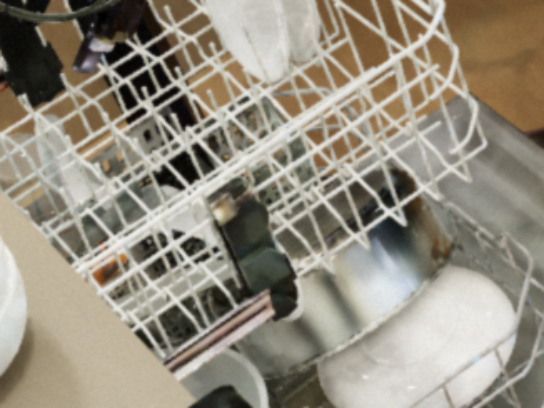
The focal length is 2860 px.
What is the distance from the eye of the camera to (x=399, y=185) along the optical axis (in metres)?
2.911

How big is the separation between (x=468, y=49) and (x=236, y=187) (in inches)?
49.23

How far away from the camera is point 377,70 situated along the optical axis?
99.15 inches

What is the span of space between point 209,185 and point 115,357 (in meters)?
0.362

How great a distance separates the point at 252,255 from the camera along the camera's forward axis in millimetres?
2538

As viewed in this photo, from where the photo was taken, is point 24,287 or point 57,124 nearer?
point 24,287

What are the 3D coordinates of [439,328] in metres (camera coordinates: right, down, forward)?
(0.167, 0.124, 2.841)

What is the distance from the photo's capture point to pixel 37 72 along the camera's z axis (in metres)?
2.940

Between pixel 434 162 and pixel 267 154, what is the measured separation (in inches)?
25.57

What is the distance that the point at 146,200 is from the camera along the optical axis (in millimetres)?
2771

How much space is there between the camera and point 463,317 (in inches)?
111.92

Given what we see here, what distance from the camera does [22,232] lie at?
228.5cm

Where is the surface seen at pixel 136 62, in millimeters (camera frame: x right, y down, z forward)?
(-157, -164, 3315)

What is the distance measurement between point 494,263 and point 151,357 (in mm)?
1051

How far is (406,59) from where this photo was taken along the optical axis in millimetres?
3751

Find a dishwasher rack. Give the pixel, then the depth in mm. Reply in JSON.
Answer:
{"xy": [262, 297], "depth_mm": 2557}
